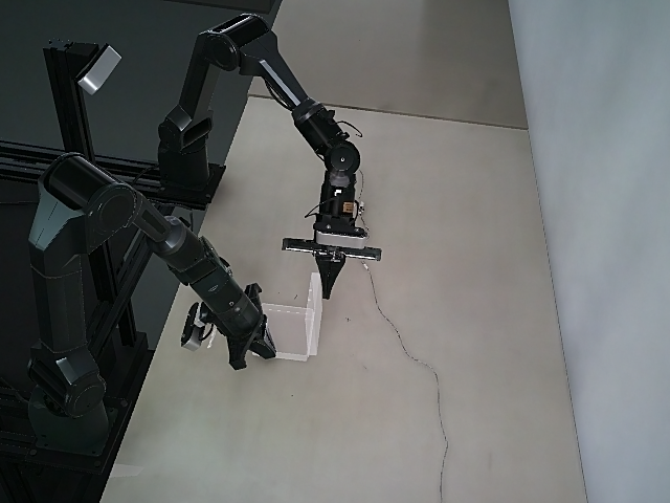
**Length of the straight line joining pixel 200,47 and pixel 284,92?
(A) 0.18 metres
(B) 0.12 metres**
(A)

**More than 0.5 metres between the camera and the translucent case near 296,344?
(A) Yes
(B) No**
(A)

**Say which is more distant from the camera: pixel 48,302 or pixel 525,456.
(A) pixel 525,456
(B) pixel 48,302**
(A)

**If I drew a straight line from the translucent case near 296,344 to pixel 48,302, how long would it be?
(A) 0.48 metres
(B) 1.81 metres
(C) 0.93 metres**
(A)

**Ranking pixel 200,47 and pixel 244,122 by distance from the camera, which comes out farther?
(A) pixel 200,47
(B) pixel 244,122**
(B)

**Depth reading at pixel 498,111?
(A) 8.68 metres
(B) 1.83 metres
(C) 3.99 metres
(D) 18.91 metres**
(B)

**Give me the range from the camera to pixel 409,311.
(A) 1.32 metres
(B) 2.06 metres**
(A)

**I'd like to know the distance between pixel 525,456 and pixel 244,122.
(A) 0.46 metres
(B) 1.00 metres**
(B)

